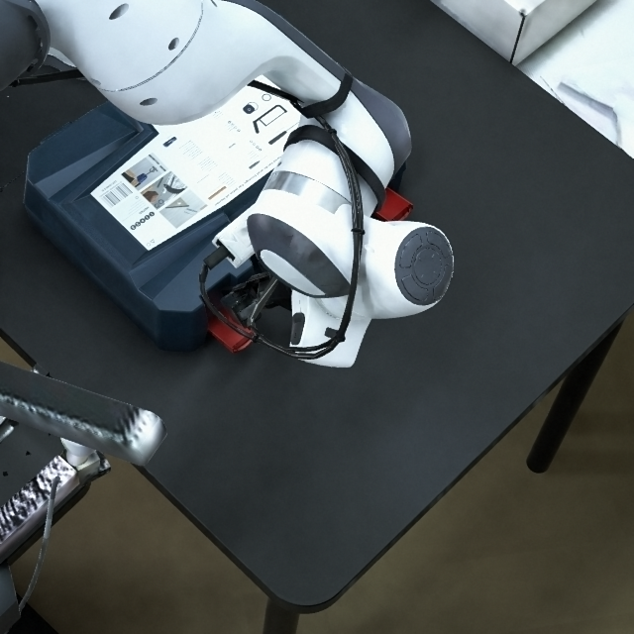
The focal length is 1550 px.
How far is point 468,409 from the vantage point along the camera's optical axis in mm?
1676

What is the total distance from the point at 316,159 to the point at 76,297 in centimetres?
46.4

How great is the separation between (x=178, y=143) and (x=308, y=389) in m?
0.31

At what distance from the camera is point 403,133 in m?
1.37

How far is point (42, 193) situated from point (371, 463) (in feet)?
1.50

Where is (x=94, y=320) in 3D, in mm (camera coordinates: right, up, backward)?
(-243, -4, -1694)

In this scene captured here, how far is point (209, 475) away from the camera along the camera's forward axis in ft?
5.30

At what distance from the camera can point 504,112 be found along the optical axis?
1875mm

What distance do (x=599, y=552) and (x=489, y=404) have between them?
804 mm

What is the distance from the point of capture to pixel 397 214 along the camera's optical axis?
68.66 inches

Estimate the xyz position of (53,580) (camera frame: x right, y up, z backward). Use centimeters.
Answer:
(-39.2, -39.2, -230.9)

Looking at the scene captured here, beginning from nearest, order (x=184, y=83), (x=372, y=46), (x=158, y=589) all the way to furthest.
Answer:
(x=184, y=83) < (x=372, y=46) < (x=158, y=589)

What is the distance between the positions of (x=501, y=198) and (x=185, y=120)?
68.8cm

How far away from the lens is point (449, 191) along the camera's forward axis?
5.946ft

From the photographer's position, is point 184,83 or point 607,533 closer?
point 184,83

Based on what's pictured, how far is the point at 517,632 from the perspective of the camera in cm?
232.4

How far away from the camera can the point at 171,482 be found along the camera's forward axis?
160.8cm

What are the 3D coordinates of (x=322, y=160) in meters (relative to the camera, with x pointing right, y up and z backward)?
(0.005, 0.135, -1.341)

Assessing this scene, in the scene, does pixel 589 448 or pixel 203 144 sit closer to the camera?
pixel 203 144

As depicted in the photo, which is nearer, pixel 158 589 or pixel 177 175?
pixel 177 175

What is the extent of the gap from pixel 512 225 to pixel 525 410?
237mm

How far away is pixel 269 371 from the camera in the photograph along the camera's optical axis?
66.14 inches

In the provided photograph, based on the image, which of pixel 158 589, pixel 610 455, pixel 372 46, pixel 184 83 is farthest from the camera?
pixel 610 455
